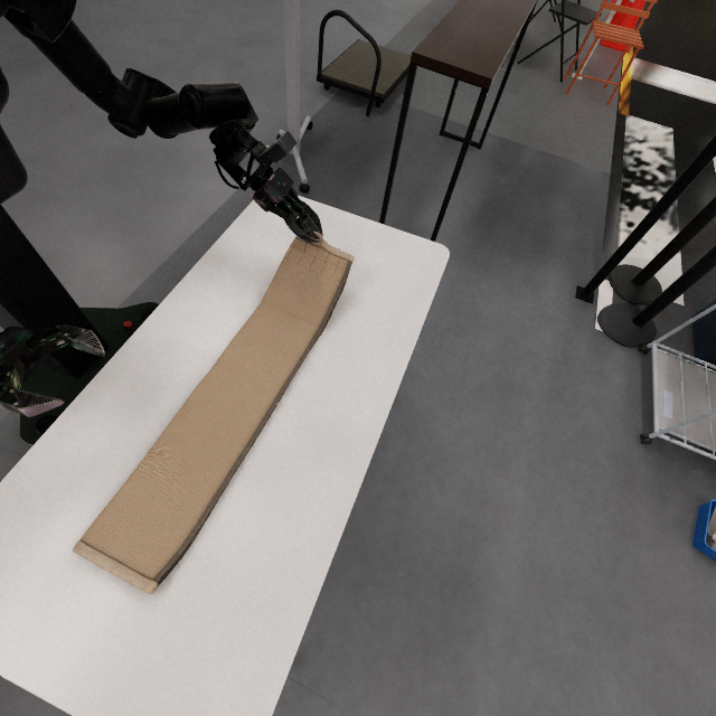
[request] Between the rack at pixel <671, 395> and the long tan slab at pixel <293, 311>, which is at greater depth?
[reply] It would be the rack.
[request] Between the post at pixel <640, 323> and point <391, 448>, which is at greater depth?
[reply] It would be the post at pixel <640, 323>.
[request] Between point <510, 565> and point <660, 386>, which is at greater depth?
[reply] It would be point <660, 386>.
